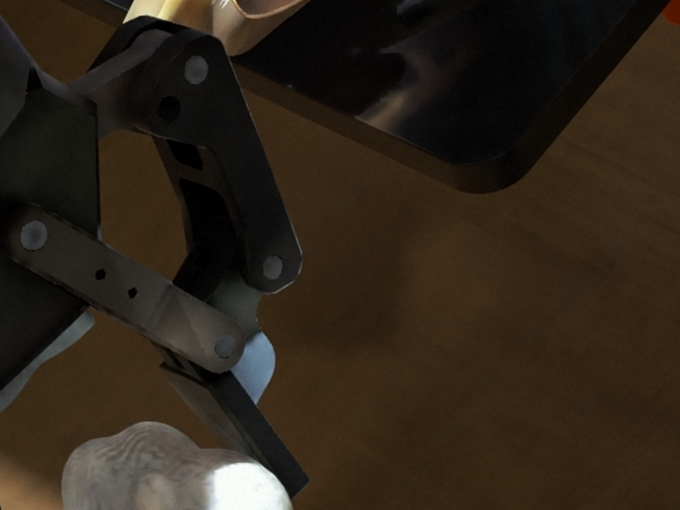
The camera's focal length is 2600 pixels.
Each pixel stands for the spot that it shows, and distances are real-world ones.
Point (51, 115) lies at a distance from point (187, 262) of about 60 mm.
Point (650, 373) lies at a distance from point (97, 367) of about 424 mm.
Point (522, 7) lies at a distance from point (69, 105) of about 522 mm.
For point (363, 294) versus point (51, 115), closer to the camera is point (51, 115).
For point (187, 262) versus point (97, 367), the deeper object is point (97, 367).
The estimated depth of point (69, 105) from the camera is 515 mm.
